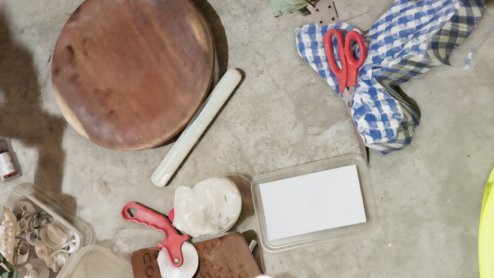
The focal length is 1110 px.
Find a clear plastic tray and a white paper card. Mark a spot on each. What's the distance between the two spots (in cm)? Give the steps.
Clear plastic tray: pixel (351, 229), depth ≈ 173.5 cm
White paper card: pixel (284, 215), depth ≈ 175.9 cm
Difference in the image plane ≈ 10.7 cm
Depth difference = 175.9 − 173.5 = 2.4 cm
Straight-line distance = √(difference in the image plane² + depth difference²) = √(10.7² + 2.4²) = 11.0 cm
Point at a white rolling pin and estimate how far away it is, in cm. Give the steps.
Position in the image: (225, 84)
Edge pixels: (155, 184), (237, 70)
Size in the image = √((237 − 155)² + (184 − 70)²) = 140 px
True size ≈ 22.7 cm
Distance from the camera = focal length × true size ÷ size in the image = 1110 × 22.7 ÷ 140 = 180.0 cm
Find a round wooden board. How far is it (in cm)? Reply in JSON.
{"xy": [135, 57], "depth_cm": 182.4}
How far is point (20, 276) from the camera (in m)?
1.80
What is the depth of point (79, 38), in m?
1.85
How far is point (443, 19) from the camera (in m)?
1.70
